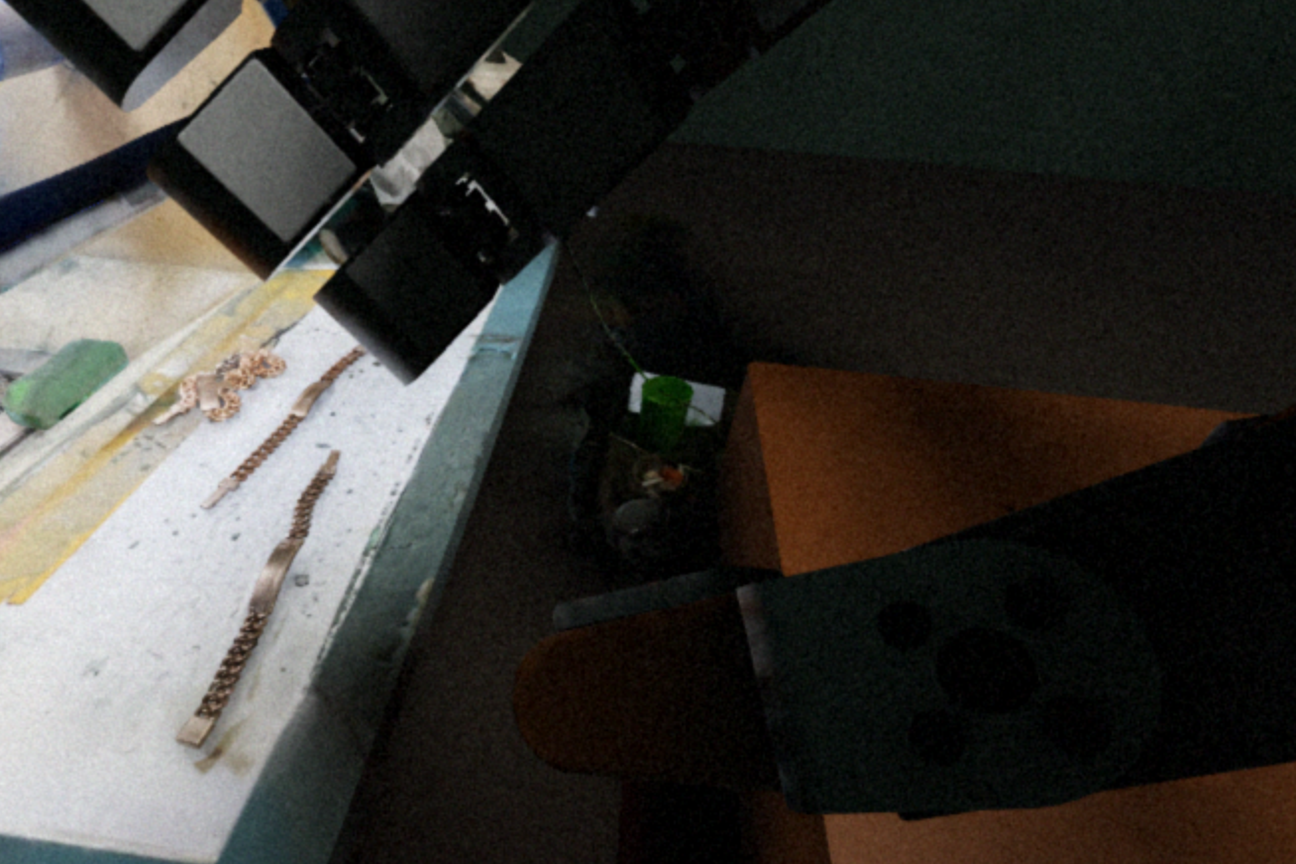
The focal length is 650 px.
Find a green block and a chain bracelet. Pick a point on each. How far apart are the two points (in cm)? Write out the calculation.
Green block: pixel (82, 379), depth ≈ 46.9 cm
Chain bracelet: pixel (205, 726), depth ≈ 25.1 cm
Gap across the image ≈ 27.5 cm
Depth gap = 46.9 - 25.1 = 21.8 cm
Straight-line distance = √(gap across the image² + depth gap²) = √(27.5² + 21.8²) = 35.1 cm
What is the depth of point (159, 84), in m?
0.133
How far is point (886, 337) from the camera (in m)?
1.437
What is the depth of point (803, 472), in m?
0.529
